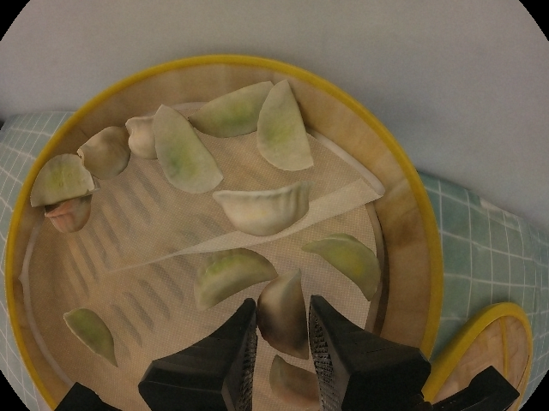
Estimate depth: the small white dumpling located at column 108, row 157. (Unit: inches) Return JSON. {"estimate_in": 4.7}
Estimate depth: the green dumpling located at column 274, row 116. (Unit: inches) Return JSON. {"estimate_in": 5.3}
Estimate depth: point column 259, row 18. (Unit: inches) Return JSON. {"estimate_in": 3.9}
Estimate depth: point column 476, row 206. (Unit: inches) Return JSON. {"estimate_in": 6.8}
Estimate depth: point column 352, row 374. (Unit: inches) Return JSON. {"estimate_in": 1.5}
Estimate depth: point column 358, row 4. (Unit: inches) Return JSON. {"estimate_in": 3.0}
